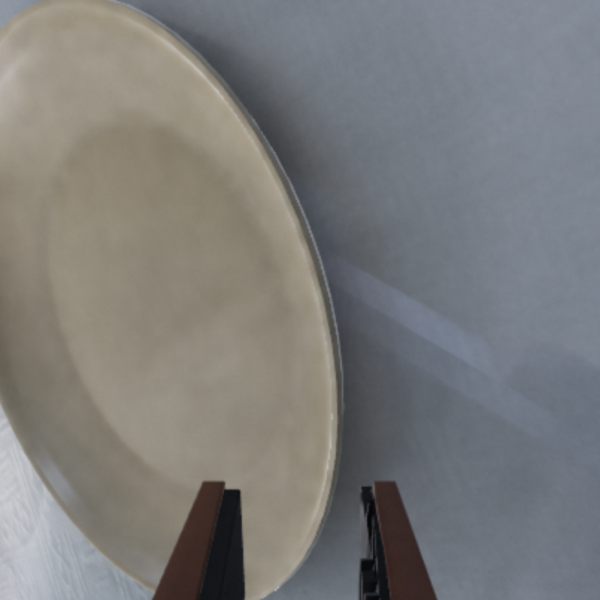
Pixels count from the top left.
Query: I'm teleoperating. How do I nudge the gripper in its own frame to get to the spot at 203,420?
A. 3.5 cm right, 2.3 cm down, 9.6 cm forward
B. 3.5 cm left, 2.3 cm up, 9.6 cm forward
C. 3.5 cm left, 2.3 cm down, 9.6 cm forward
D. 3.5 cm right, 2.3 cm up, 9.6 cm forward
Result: C
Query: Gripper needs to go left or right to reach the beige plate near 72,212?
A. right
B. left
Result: B
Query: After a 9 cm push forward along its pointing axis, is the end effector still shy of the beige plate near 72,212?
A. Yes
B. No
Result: A
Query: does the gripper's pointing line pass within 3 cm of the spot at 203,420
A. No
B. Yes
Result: A
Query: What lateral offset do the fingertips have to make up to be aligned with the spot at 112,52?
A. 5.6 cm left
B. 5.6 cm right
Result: A
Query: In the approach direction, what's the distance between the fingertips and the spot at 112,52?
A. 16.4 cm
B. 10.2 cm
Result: B
